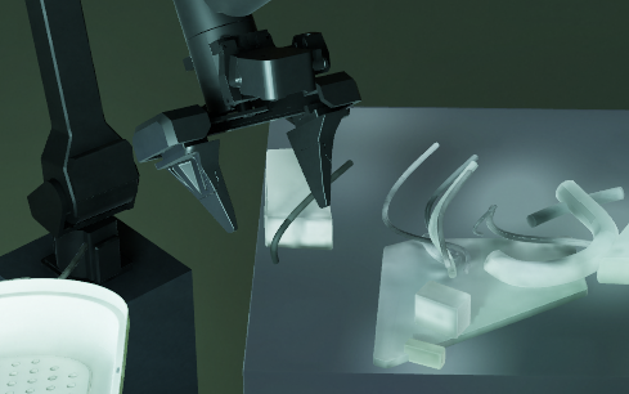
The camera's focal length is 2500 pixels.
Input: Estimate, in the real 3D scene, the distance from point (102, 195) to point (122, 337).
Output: About 1.3 ft.
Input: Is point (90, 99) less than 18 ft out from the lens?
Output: Yes.
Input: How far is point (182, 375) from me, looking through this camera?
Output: The camera is 8.0 ft from point (182, 375).
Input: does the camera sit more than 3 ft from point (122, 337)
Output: Yes.
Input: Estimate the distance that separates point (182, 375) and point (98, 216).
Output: Around 0.7 ft, point to point.
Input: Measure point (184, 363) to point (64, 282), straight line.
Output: That's roughly 1.5 ft.
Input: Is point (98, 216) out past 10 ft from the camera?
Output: No.
